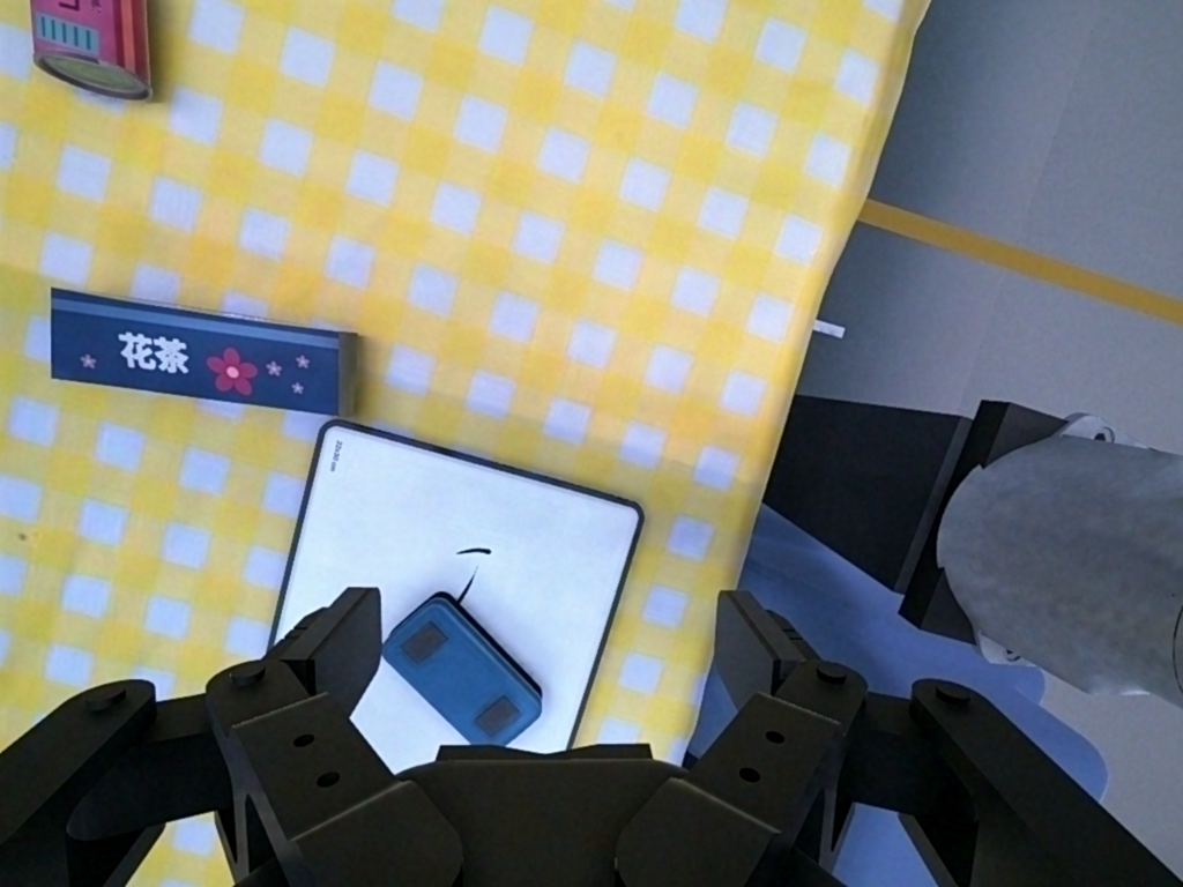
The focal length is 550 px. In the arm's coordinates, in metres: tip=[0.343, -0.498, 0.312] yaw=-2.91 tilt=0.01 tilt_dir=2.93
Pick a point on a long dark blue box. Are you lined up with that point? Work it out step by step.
Long dark blue box: pixel (237, 349)
Spot straight below the gripper: (556, 458)
Error right in the picture ≈ -0.190 m
Error up in the picture ≈ 0.069 m
Picture right, in the arm's axes = (cos(yaw), sin(yaw)) = (cos(-2.91), sin(-2.91)) = (-0.973, -0.230)
Picture up, in the arm's axes = (-sin(yaw), cos(yaw)) = (0.230, -0.973)
Move = error right × picture right + error up × picture up = -0.190 × (-0.973, -0.230) + 0.069 × (0.230, -0.973) = (0.201, -0.023) m
New position = tip + move = (0.343, -0.498) + (0.201, -0.023) = (0.544, -0.521) m
Distance to move = √(0.201² + (-0.023)²) = 0.202 m
Lined up (within 0.02 m)? 0.202 ≥ 0.02, so no
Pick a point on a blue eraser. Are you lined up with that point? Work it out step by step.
Blue eraser: pixel (505, 694)
Spot straight below the gripper: (556, 458)
Error right in the picture ≈ -0.032 m
Error up in the picture ≈ -0.160 m
Picture right, in the arm's axes = (cos(yaw), sin(yaw)) = (cos(-2.91), sin(-2.91)) = (-0.973, -0.230)
Picture up, in the arm's axes = (-sin(yaw), cos(yaw)) = (0.230, -0.973)
Move = error right × picture right + error up × picture up = -0.032 × (-0.973, -0.230) + (-0.160) × (0.230, -0.973) = (-0.006, 0.163) m
New position = tip + move = (0.343, -0.498) + (-0.006, 0.163) = (0.337, -0.335) m
Distance to move = √((-0.006)² + 0.163²) = 0.163 m
Lined up (within 0.02 m)? 0.163 ≥ 0.02, so no
